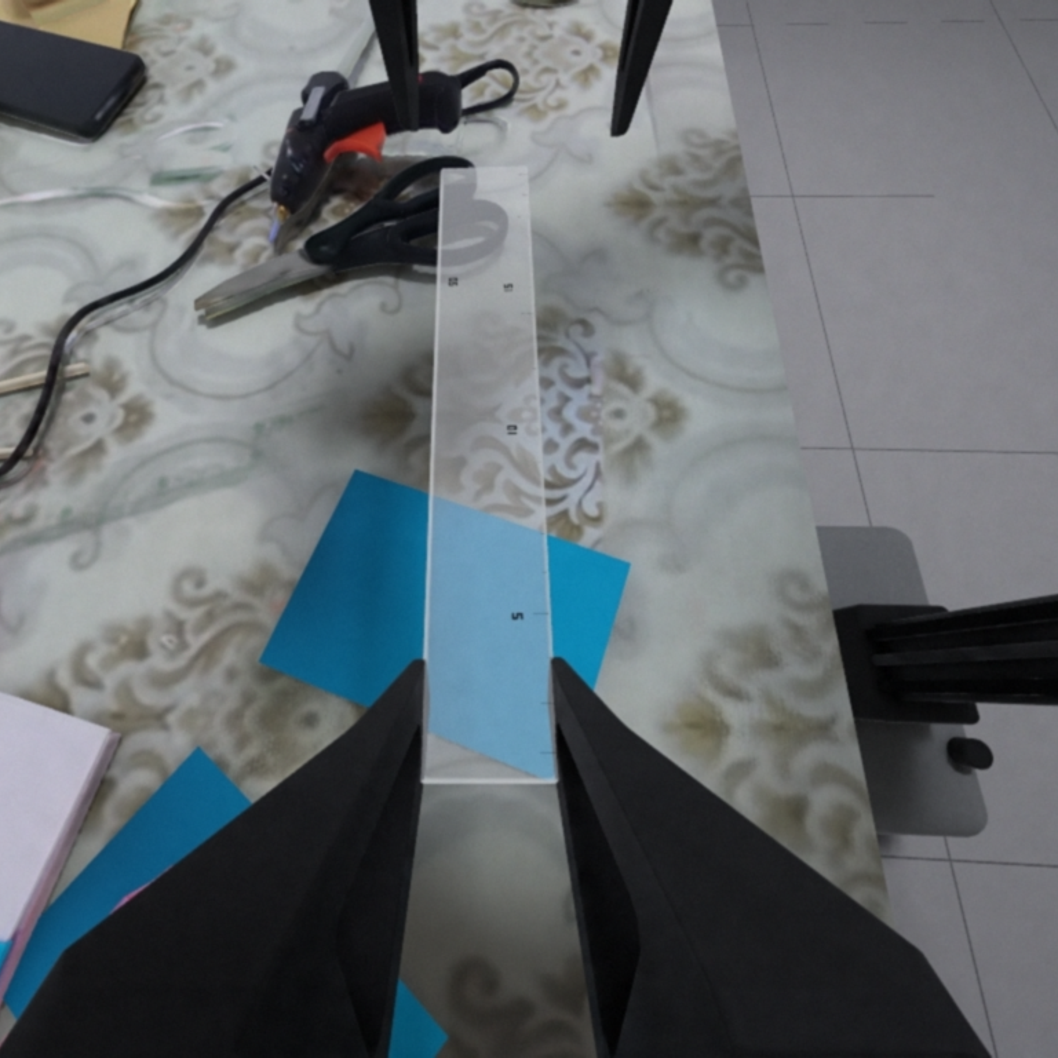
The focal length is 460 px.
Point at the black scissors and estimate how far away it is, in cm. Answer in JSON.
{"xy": [278, 272], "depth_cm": 28.1}
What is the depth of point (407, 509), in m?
0.238
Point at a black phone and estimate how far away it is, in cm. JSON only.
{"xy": [40, 66], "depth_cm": 35.0}
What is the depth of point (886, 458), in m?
1.051
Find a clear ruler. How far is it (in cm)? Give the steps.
Location: (482, 588)
Opposite edges: (429, 475), (542, 475)
Apparent span = 542 − 429 = 113 px
Physical span ≈ 3.0 cm
Distance from the camera = focal length × physical span ÷ apparent span = 460 × 3.0 ÷ 113 = 12.2 cm
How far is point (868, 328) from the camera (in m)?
1.164
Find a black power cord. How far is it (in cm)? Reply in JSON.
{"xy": [37, 413], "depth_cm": 25.4}
